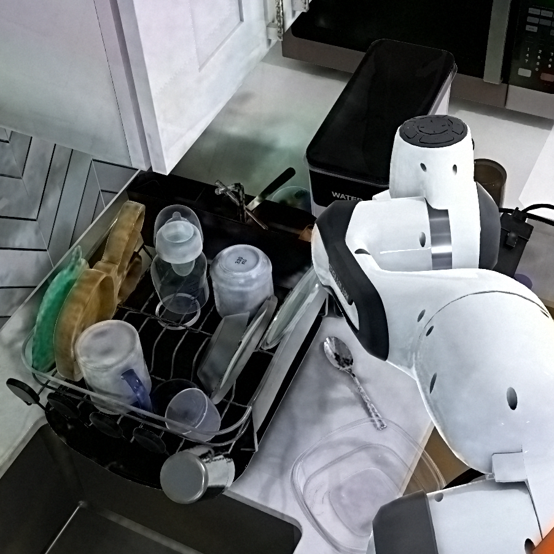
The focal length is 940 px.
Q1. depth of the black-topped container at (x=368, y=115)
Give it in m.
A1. 1.269 m

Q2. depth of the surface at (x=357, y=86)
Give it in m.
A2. 1.316 m

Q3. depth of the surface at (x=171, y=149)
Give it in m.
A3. 1.032 m

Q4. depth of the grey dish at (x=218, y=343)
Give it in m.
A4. 1.169 m

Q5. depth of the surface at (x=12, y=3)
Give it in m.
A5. 0.958 m

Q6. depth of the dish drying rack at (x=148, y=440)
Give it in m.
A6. 1.093 m

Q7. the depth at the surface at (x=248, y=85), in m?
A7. 1.767 m

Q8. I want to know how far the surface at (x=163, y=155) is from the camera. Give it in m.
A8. 1.021 m

